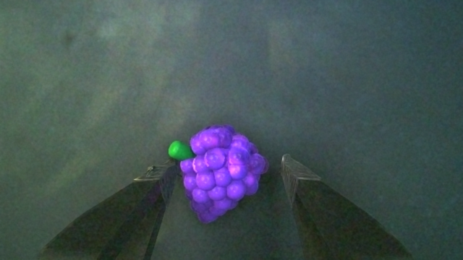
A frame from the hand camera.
The gripper's remaining advance to be level with the point at <133, 81> is 4.6 centimetres.
In this image, the point at <190, 18> sits on the gripper's left.
Relative to the end effector, the point at <375, 112> falls on the right.
To be in line with the point at <133, 81>, the fingertips should slide 6.9 centimetres to the left.
Measured along the approach axis, the fingertips are short of the point at <375, 112> by 3.4 centimetres.
In the gripper's forward direction, the gap from the tips to the point at <190, 18> measures 7.2 centimetres.
